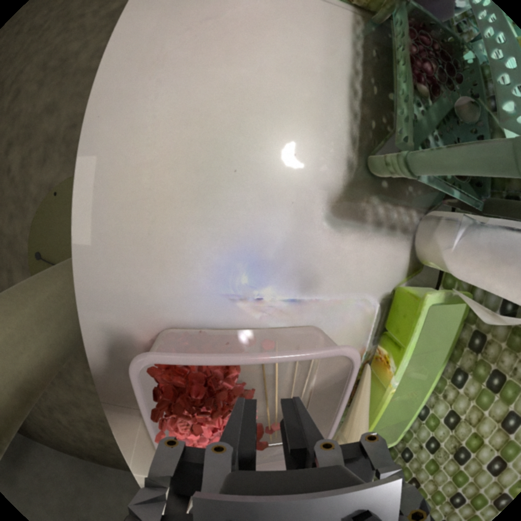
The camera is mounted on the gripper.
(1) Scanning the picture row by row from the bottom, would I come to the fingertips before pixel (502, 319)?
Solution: Yes.
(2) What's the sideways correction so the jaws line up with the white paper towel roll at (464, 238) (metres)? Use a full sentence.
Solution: In the left-right direction, the white paper towel roll at (464, 238) is displaced from the claw by 0.221 m right.
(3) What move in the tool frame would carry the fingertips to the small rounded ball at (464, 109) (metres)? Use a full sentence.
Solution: In the gripper's frame, the offset from the fingertips to the small rounded ball at (464, 109) is 0.269 m right, 0.305 m up and 0.028 m forward.
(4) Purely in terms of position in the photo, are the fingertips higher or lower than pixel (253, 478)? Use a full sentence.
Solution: In the photo, the fingertips appear higher than pixel (253, 478).
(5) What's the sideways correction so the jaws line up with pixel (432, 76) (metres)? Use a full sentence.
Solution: In the left-right direction, pixel (432, 76) is displaced from the claw by 0.210 m right.
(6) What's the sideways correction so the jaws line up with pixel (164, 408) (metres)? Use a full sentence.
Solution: In the left-right direction, pixel (164, 408) is displaced from the claw by 0.105 m left.
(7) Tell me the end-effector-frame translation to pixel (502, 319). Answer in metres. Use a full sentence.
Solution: The fingertips will meet pixel (502, 319) after a gripper-frame move of 0.259 m right, 0.036 m up and 0.027 m forward.
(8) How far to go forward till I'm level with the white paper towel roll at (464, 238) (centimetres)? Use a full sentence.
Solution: Measured along the approach axis, the fingertips are short of the white paper towel roll at (464, 238) by 5.5 cm.
